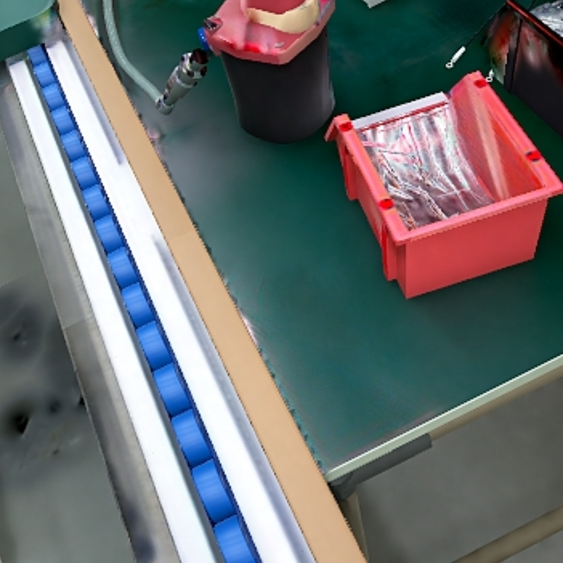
the spot at (x=350, y=21) or the red bin located at (x=512, y=215) nearer to camera
Answer in JSON.
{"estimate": "red bin located at (x=512, y=215)"}

Given the spot at (x=416, y=270) and the spot at (x=117, y=133), return the one closer to the camera. Answer in JSON.
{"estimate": "spot at (x=416, y=270)"}

Please tell me the depth of the spot at (x=517, y=305) as seen from the camera. Give it in cm. Answer in JSON.
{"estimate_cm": 46.0}

Compute the depth difference, the spot at (x=209, y=0) minus the spot at (x=318, y=448). Give it in cm. Answer in JSON.
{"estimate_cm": 28.2}

At what distance from the camera does the spot at (x=550, y=231) appear (cm)? Answer in JSON.
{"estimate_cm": 48.9}

Measure the straight-line distance from the red bin located at (x=512, y=215) to the spot at (x=350, y=21). Give it in cm. Answer in JSON.
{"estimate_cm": 31.0}

